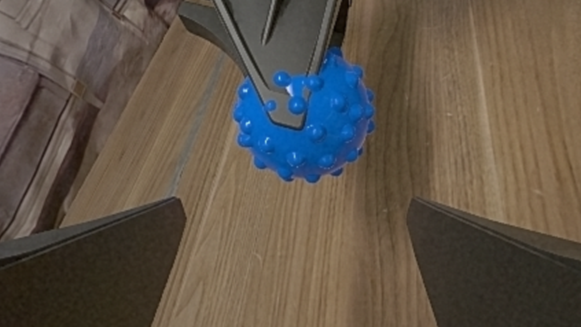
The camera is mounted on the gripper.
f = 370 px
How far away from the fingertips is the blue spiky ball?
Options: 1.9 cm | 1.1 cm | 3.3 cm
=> 3.3 cm
